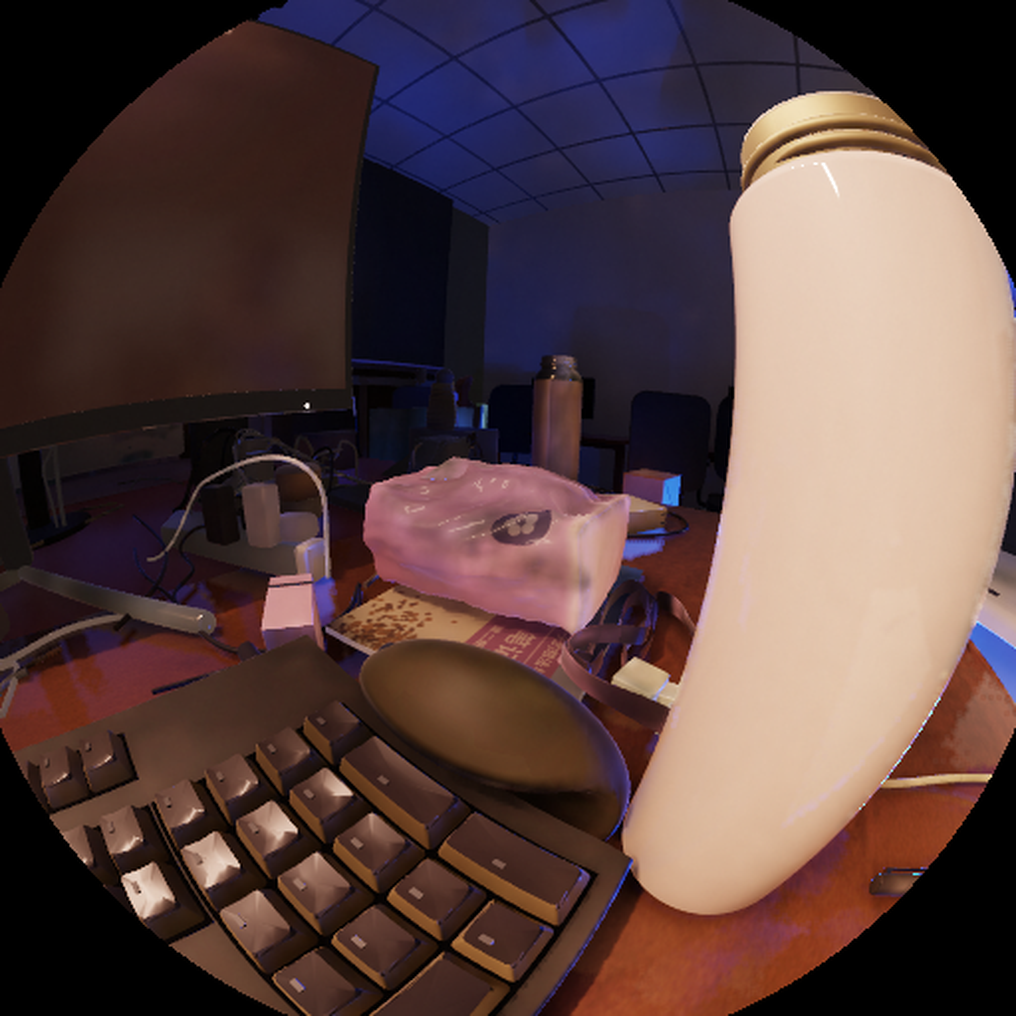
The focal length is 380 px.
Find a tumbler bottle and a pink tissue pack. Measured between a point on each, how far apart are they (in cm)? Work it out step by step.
Tumbler bottle: pixel (824, 223), depth ≈ 3.0 cm
Pink tissue pack: pixel (455, 548), depth ≈ 18.5 cm
Difference in the image plane ≈ 9.3 cm
Depth difference = 18.5 - 3.0 = 15.5 cm
Straight-line distance = √(difference in the image plane² + depth difference²) = √(9.3² + 15.5²) = 18.1 cm
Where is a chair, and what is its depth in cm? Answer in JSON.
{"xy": [659, 431], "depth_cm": 176.4}
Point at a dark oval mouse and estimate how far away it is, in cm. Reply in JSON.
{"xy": [493, 725], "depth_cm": 9.0}
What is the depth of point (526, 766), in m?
0.08
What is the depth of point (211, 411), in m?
0.19
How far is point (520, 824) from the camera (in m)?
0.08
